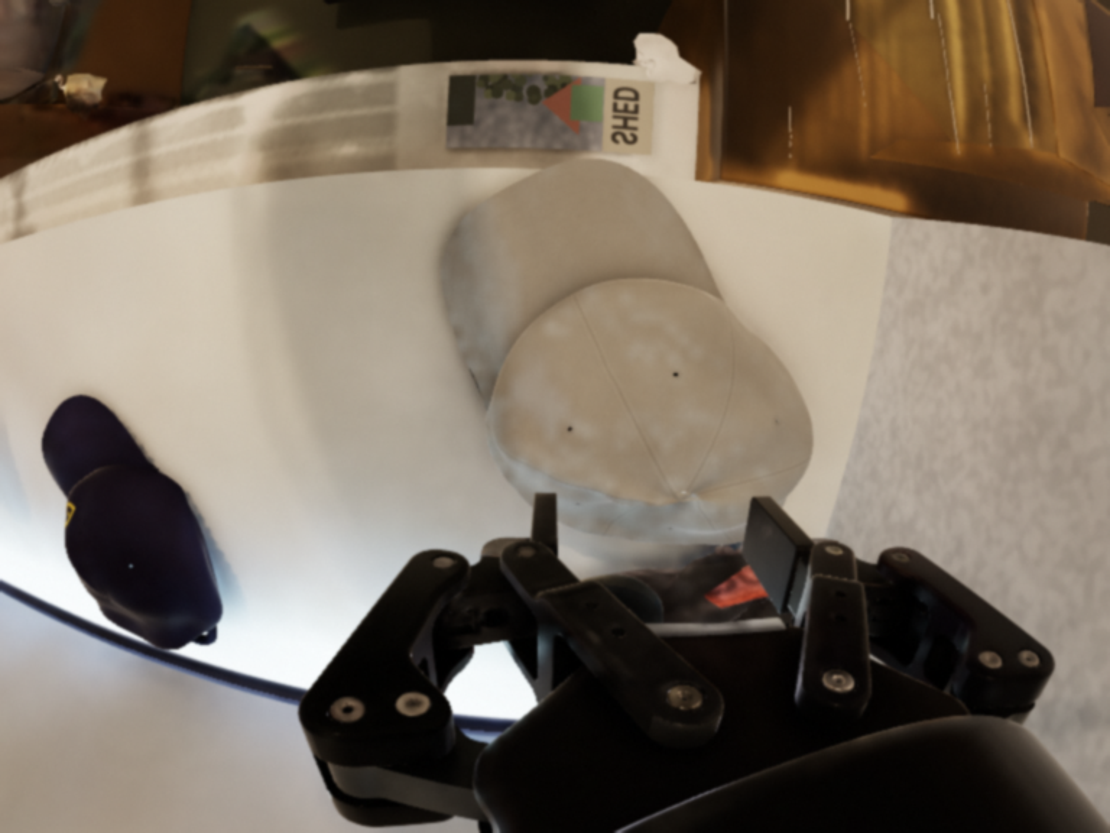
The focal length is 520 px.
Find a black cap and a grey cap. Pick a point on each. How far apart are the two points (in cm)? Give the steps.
Black cap: pixel (143, 530), depth ~ 32.8 cm
Grey cap: pixel (558, 253), depth ~ 28.2 cm
Offset in the image plane ~ 38.7 cm
Depth offset = 32.8 - 28.2 = 4.6 cm
Total distance = sqrt(offset in the image plane**2 + depth offset**2) = sqrt(38.7**2 + 4.6**2) = 39.0 cm
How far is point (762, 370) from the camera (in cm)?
26.3
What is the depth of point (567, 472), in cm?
25.2
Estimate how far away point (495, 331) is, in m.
0.305
